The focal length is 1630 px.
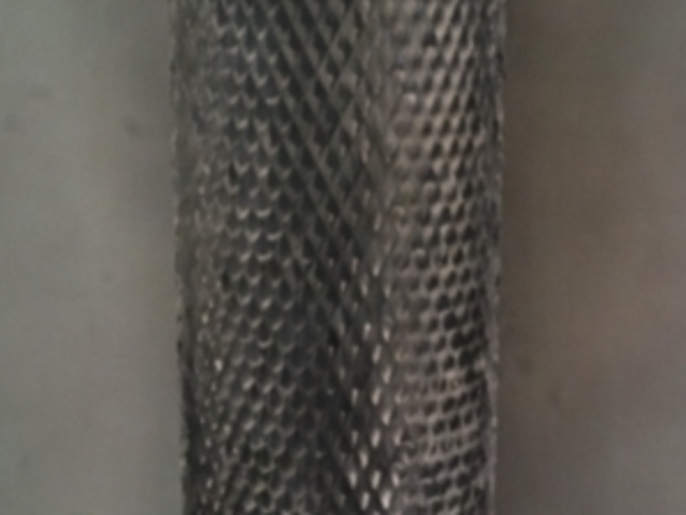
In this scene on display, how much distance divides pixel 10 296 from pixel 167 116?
0.078 feet

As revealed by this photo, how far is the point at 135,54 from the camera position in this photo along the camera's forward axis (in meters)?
0.162

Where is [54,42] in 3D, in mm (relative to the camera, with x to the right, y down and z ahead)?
(-28, -21, 162)

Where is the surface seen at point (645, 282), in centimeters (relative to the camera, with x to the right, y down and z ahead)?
(3.1, 0.3, 16.2)

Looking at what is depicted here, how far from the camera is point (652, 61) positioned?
0.526 ft

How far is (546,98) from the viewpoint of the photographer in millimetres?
161

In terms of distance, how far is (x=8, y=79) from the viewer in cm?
16.2

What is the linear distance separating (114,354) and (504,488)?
0.137ft

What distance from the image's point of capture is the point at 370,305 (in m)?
0.115

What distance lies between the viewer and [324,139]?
0.112 meters

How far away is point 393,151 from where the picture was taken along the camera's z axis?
113mm

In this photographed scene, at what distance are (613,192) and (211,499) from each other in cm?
5.9

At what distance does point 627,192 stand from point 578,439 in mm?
26

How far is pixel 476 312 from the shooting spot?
121 millimetres

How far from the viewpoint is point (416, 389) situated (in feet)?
0.386

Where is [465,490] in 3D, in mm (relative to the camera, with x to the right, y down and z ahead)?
(9, 18, 123)

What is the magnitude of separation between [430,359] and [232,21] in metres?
0.028
